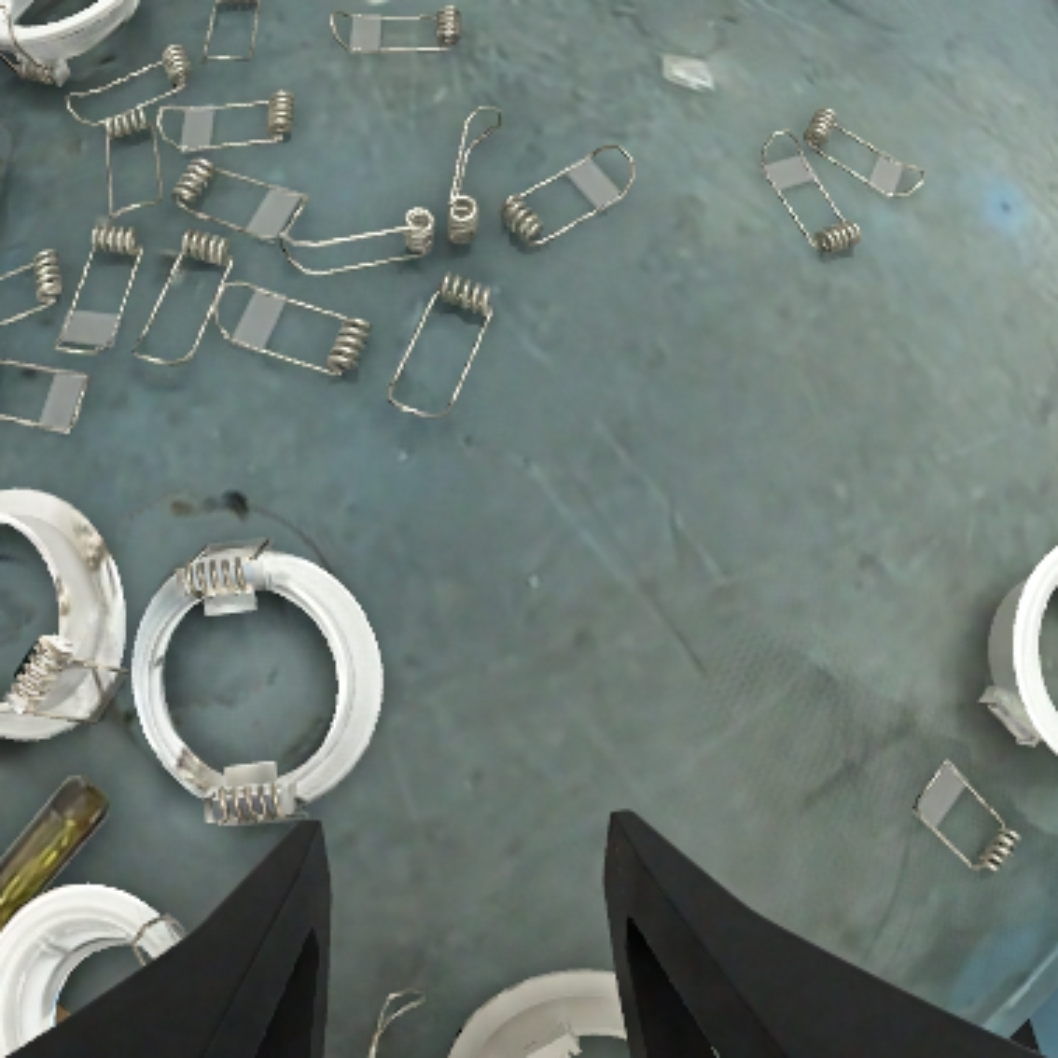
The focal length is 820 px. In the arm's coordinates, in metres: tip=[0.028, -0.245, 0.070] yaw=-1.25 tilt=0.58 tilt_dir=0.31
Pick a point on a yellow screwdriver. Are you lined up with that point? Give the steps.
Yellow screwdriver: pixel (6, 891)
Going straight down, the gripper lands at: (455, 784)
Gap right in the image ≈ -0.108 m
Gap up in the image ≈ -0.030 m
Image right, in the arm's axes = (cos(yaw), sin(yaw)) = (cos(-1.25), sin(-1.25)) = (0.315, -0.949)
Image up, in the arm's axes = (-sin(yaw), cos(yaw)) = (0.949, 0.315)
Move = gap right × image right + gap up × image up = -0.108 × (0.315, -0.949) + (-0.030) × (0.949, 0.315) = (-0.062, 0.093) m
Goal = tip + move = (0.028, -0.245) + (-0.062, 0.093) = (-0.034, -0.152) m
Length of the move = √((-0.062)² + 0.093²) = 0.112 m
Lined up (within 0.02 m)? 0.112 ≥ 0.02, so no
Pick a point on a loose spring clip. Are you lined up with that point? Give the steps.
Loose spring clip: pixel (93, 328)
Going straight down, the gripper lands at: (455, 784)
Gap right in the image ≈ -0.093 m
Gap up in the image ≈ 0.112 m
Image right, in the arm's axes = (cos(yaw), sin(yaw)) = (cos(-1.25), sin(-1.25)) = (0.315, -0.949)
Image up, in the arm's axes = (-sin(yaw), cos(yaw)) = (0.949, 0.315)
Move = gap right × image right + gap up × image up = -0.093 × (0.315, -0.949) + 0.112 × (0.949, 0.315) = (0.077, 0.124) m
Goal = tip + move = (0.028, -0.245) + (0.077, 0.124) = (0.105, -0.121) m
Length of the move = √(0.077² + 0.124²) = 0.146 m
Lined up (within 0.02 m)? 0.146 ≥ 0.02, so no
